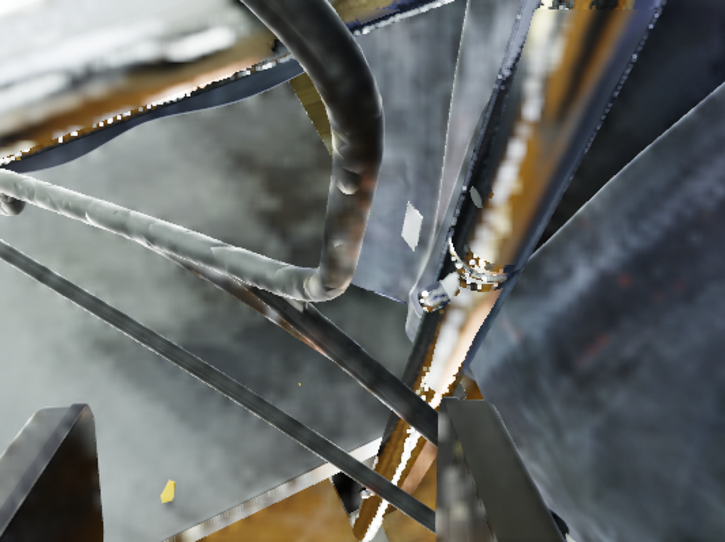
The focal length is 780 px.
Prompt: wrist cam: the black hanger at [347, 116] above or below the jaws' center line, how far
Use cm. A rough figure will do.
Response: up: 4

Prompt: Camera distance of the black hanger at [347, 116], in cm? A rough figure will do. Number only.
Response: 9

Prompt: How far should the fingers shift up or down, in the wrist frame, to be in line with the point at [592, 53], in cm? A rough figure will do.
Response: up: 5

Prompt: how far ahead along the gripper direction is the point at [592, 53]
Use cm. A rough figure will do. Number only.
Response: 5

Prompt: I'm the arm. In my wrist camera, how far is the point at [185, 501] above or below where I'm pointing, in cm? A rough figure will do.
Response: down: 21

